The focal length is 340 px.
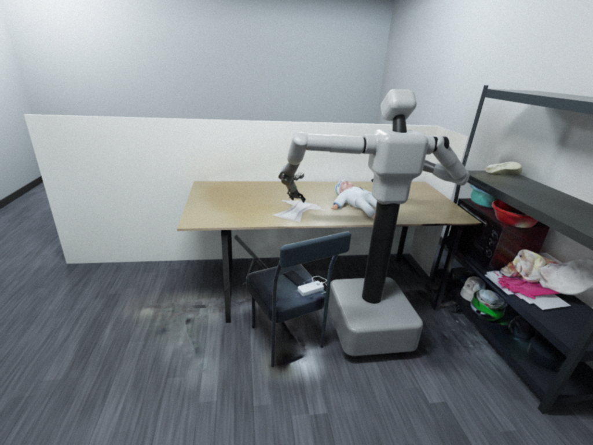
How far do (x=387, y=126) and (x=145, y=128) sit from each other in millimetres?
1852

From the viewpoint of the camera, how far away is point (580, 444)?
5.490 feet

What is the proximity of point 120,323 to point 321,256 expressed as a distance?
1514 millimetres

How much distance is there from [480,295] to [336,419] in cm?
130.0

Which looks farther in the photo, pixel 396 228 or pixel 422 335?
pixel 396 228

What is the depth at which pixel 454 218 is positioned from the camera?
2273 millimetres

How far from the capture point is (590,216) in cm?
176.1

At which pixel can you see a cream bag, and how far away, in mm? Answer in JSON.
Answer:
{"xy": [534, 264], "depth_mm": 2099}

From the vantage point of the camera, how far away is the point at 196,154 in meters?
2.61

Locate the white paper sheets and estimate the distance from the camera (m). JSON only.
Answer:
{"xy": [558, 303], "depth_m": 1.958}

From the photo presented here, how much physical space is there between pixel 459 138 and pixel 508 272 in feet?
3.30

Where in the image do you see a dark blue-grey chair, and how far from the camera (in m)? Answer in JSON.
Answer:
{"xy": [283, 305], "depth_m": 1.869}

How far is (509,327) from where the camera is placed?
86.84 inches

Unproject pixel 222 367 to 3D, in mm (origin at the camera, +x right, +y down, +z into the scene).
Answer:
(-435, 849, 1981)

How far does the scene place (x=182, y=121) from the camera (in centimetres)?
249.6

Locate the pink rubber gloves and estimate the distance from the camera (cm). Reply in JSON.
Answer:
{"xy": [521, 283], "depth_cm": 208.6}

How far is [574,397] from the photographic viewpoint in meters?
1.79

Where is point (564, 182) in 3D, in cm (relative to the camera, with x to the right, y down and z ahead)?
(169.5, -25.1, 213.9)

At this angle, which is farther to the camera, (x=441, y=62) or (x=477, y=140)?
(x=441, y=62)

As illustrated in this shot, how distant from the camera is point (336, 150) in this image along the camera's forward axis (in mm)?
1737

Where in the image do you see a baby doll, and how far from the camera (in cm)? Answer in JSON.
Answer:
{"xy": [359, 196], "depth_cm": 230.8}

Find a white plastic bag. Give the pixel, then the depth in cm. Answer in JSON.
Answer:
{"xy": [572, 275], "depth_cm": 196.6}
